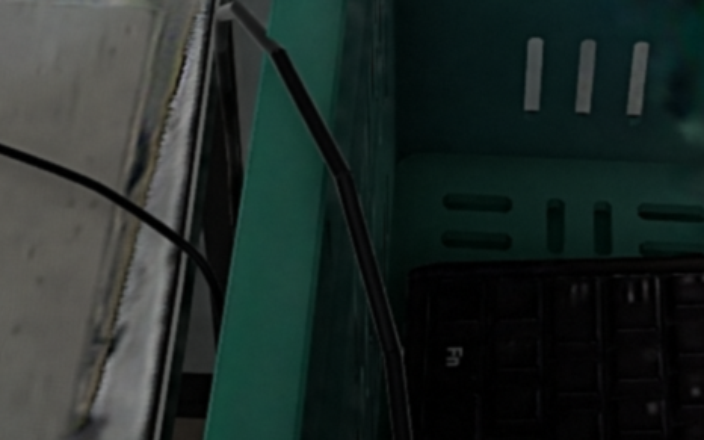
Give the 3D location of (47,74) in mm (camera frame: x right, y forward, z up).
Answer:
(-84, 500, 40)

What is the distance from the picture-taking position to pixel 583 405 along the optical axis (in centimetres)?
56.9

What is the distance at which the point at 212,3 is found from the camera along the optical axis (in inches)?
20.39

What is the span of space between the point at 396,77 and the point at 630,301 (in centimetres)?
11.3

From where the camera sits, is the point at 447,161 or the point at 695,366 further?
the point at 447,161

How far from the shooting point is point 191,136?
0.485 m

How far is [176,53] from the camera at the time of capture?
505 mm

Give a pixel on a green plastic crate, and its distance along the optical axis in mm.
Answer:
[460, 9], 606 mm

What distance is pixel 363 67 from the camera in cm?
41.6

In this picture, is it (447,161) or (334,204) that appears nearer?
(334,204)

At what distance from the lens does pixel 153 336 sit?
444mm

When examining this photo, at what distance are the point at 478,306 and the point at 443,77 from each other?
3.45 inches

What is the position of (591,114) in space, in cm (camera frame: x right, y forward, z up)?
(8.5, 64.3, 3.8)

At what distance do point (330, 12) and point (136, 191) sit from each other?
4.52 inches

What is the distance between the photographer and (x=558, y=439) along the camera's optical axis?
0.558 metres

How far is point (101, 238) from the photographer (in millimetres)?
464

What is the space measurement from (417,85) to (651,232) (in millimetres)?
98
